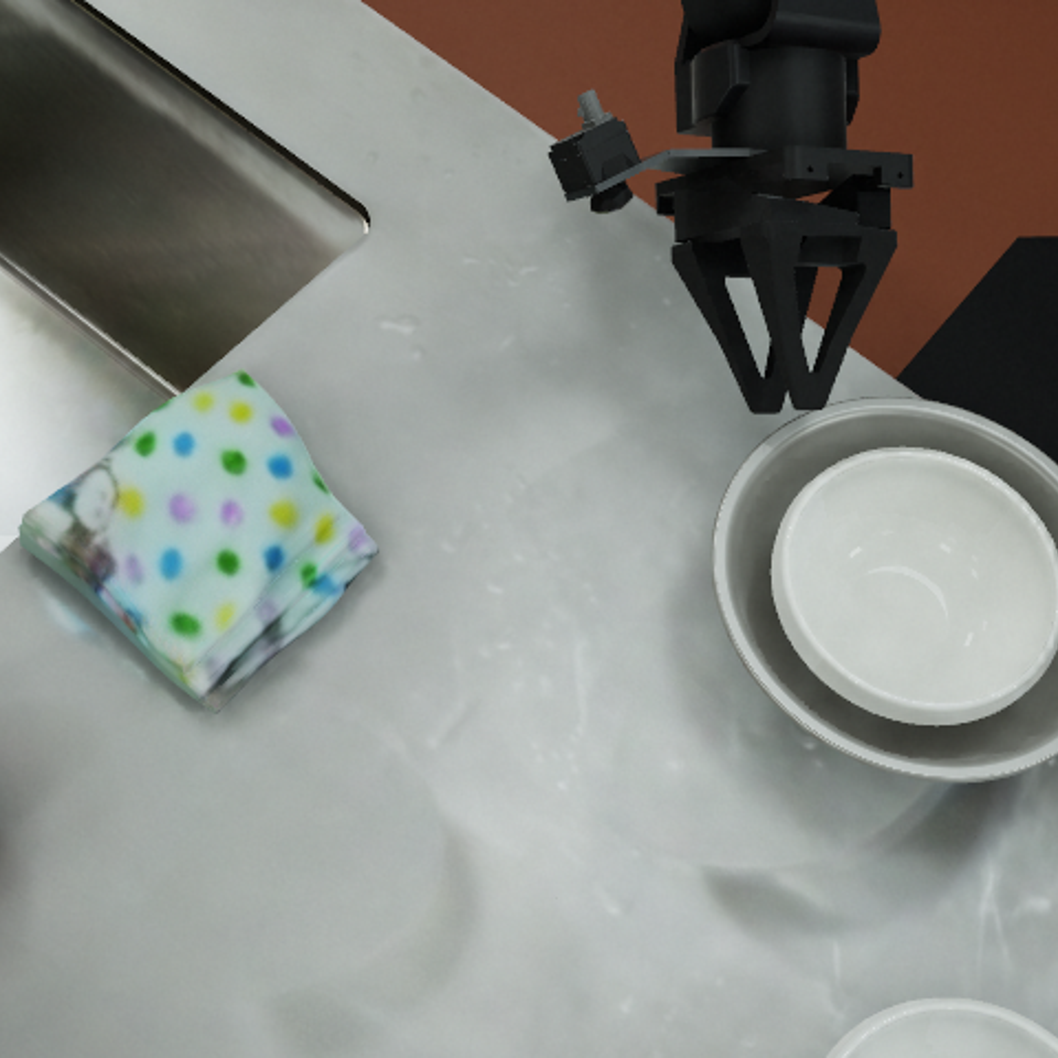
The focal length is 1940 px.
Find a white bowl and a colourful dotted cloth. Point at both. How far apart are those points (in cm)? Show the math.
White bowl: at (891, 563), depth ≈ 84.5 cm
Colourful dotted cloth: at (232, 505), depth ≈ 79.2 cm
Difference across the image ≈ 27.9 cm
Depth difference = 84.5 - 79.2 = 5.3 cm
Straight-line distance = √(difference across the image² + depth difference²) = √(27.9² + 5.3²) = 28.4 cm
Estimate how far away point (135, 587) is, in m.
0.77
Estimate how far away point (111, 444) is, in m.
1.15
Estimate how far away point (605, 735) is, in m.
0.80
